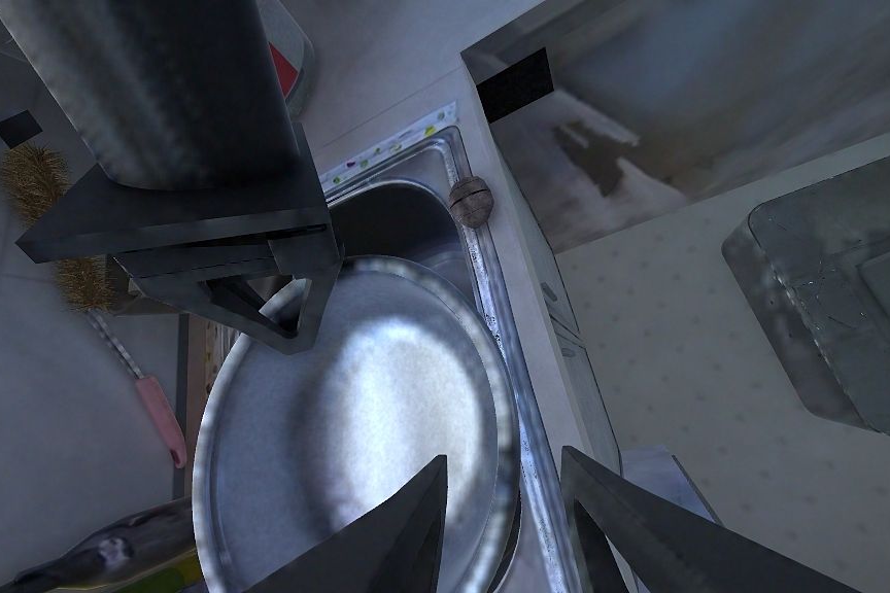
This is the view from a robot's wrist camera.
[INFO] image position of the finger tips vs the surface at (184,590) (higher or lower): higher
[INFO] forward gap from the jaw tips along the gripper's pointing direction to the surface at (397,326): 9.5 centimeters
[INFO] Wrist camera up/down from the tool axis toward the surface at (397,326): up
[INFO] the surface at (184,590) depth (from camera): 27.9 centimeters
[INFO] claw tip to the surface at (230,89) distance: 13.9 centimeters
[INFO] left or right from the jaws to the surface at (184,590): left
